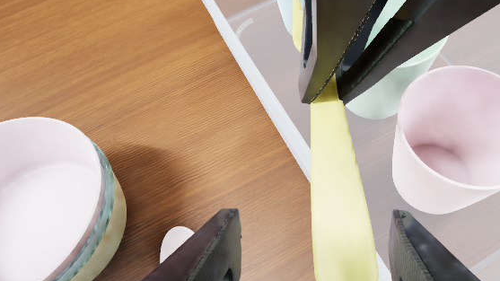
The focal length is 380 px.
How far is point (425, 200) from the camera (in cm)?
23.3
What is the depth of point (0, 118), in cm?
32.7
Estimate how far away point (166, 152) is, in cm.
30.4
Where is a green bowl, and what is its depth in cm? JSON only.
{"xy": [92, 270], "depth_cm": 23.8}
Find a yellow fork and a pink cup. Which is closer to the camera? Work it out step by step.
Yellow fork: at (333, 248), depth ≈ 13.1 cm
Pink cup: at (486, 149), depth ≈ 25.0 cm
Depths: 13.1 < 25.0
Closer: yellow fork
